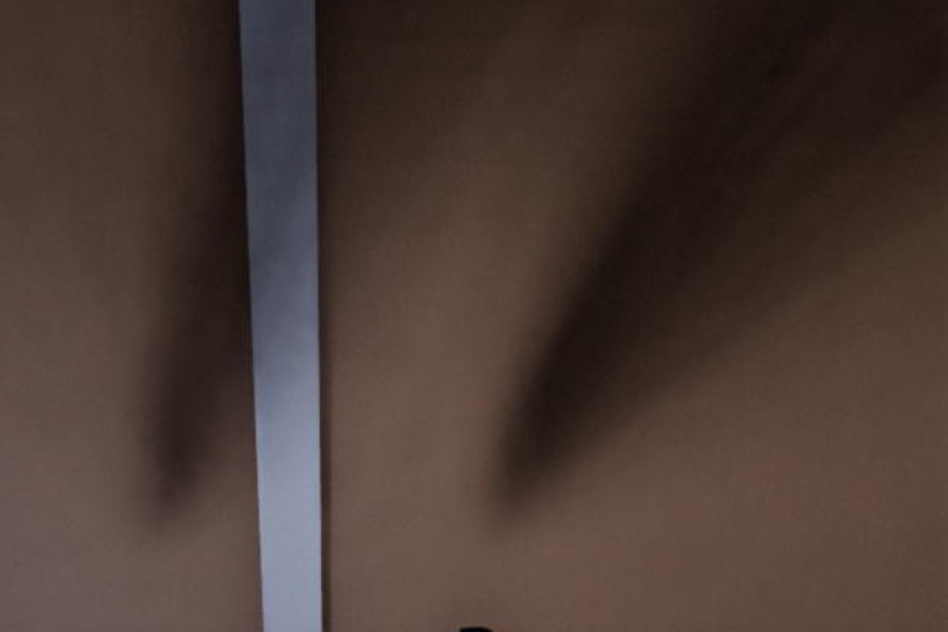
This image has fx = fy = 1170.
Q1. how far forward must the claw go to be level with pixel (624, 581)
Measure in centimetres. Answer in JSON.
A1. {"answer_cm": 1.5}

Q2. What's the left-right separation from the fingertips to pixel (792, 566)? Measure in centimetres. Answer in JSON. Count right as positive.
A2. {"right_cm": 5.4}

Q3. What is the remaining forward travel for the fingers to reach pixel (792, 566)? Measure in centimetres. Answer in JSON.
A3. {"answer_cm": 1.5}

